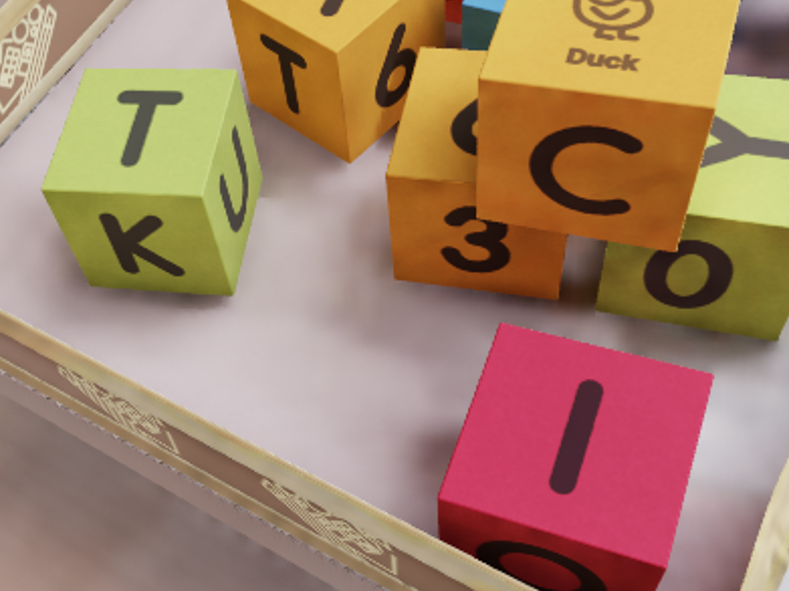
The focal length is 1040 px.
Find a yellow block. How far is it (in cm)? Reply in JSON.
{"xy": [584, 89], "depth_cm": 22.5}
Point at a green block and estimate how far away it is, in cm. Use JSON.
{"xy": [136, 202], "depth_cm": 30.2}
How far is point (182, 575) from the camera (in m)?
1.09
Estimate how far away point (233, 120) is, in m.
0.32
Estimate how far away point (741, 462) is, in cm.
27.9
